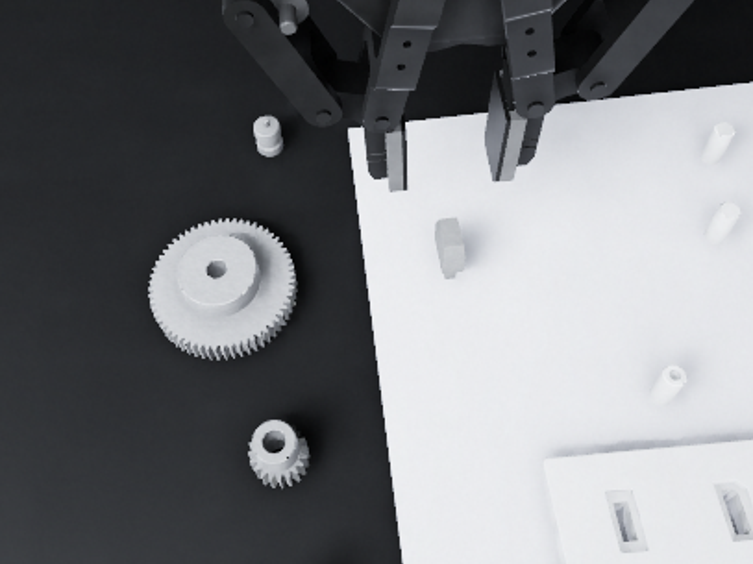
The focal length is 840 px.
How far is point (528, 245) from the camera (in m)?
0.350
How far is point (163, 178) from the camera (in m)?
0.398
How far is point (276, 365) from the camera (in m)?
0.340
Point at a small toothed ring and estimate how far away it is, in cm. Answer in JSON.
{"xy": [267, 433], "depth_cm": 30.3}
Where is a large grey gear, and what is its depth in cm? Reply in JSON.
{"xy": [256, 287], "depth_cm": 34.4}
